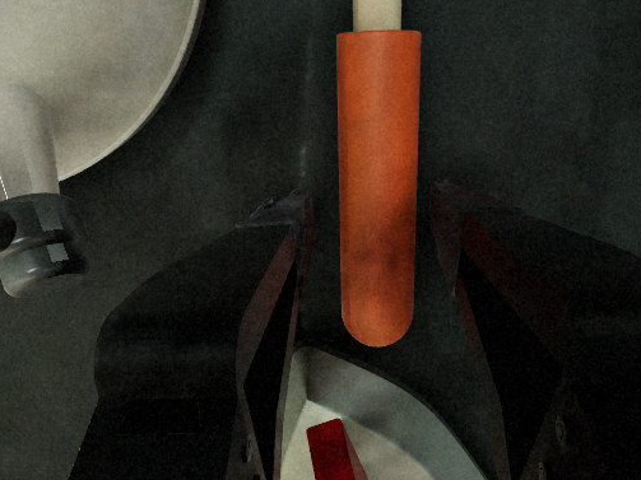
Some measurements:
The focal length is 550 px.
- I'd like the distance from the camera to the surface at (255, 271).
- About 92 mm
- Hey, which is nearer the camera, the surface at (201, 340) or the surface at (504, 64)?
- The surface at (201, 340)
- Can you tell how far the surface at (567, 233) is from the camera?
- About 100 mm
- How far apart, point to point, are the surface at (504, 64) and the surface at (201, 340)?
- About 109 mm
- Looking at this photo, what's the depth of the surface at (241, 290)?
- About 85 mm
